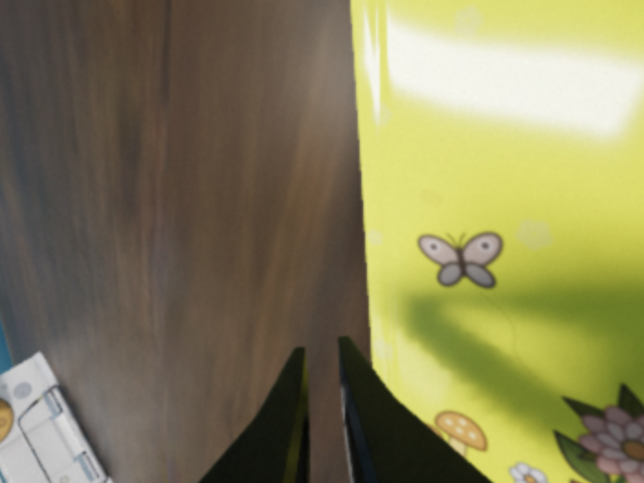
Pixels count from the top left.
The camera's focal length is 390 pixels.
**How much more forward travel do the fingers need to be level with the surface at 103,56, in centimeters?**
13 centimeters.

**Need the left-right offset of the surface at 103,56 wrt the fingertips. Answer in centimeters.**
Left by 11 centimeters.

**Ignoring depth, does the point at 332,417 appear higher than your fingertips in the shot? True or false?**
False.

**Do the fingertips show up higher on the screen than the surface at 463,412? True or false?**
True.

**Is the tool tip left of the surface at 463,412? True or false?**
True.

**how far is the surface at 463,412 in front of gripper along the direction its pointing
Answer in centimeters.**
1 centimeter.

